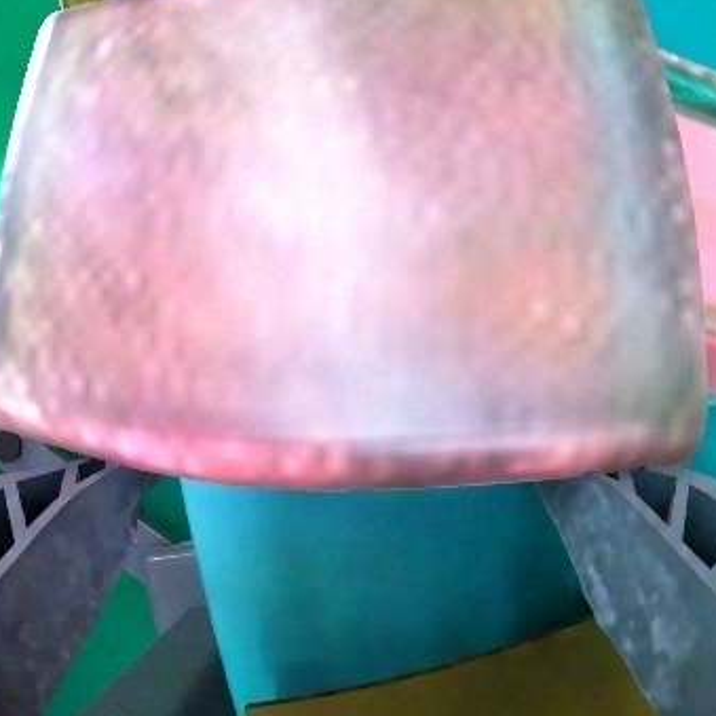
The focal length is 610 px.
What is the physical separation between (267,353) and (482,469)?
38mm

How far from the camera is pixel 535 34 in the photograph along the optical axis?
0.317 ft

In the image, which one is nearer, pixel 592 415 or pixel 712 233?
pixel 592 415

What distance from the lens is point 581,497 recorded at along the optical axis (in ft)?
0.313

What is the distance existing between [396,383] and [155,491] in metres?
1.031

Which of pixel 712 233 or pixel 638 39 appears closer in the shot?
pixel 638 39

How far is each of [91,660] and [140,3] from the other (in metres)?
1.186

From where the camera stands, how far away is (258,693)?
0.294m

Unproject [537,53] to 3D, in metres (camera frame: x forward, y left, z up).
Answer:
(0.096, -0.033, 0.053)

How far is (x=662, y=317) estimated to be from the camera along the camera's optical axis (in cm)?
9.1

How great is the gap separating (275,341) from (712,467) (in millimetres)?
316

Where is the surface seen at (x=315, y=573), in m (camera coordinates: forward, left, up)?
(0.303, 0.021, -0.112)

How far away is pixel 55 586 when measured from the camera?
7.3 cm

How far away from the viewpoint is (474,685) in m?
0.226

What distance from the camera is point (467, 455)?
0.091 meters

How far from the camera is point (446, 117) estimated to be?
0.094 meters

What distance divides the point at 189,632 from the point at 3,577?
686 mm

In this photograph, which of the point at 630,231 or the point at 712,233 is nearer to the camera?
the point at 630,231

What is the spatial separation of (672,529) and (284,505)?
0.834ft

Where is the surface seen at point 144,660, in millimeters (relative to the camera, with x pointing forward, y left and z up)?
(563, 217, -325)

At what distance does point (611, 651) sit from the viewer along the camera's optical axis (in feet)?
0.745
